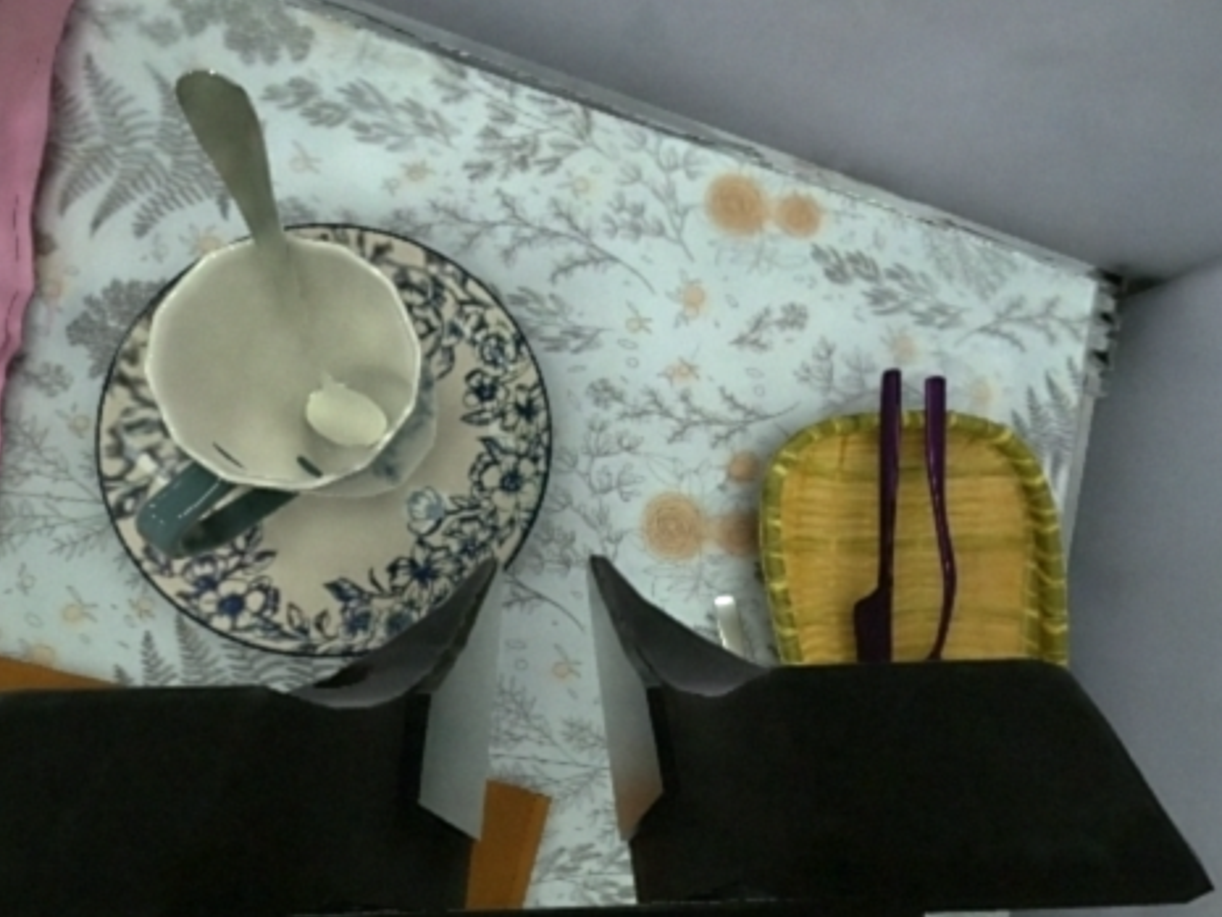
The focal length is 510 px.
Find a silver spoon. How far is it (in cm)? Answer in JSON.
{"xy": [229, 151], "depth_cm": 13.9}
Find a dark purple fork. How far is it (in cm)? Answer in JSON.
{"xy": [950, 568], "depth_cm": 27.2}
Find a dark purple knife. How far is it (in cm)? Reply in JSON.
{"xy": [873, 642], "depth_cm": 28.1}
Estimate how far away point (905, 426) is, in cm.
28.4
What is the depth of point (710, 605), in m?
0.295
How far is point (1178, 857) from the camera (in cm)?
2.7
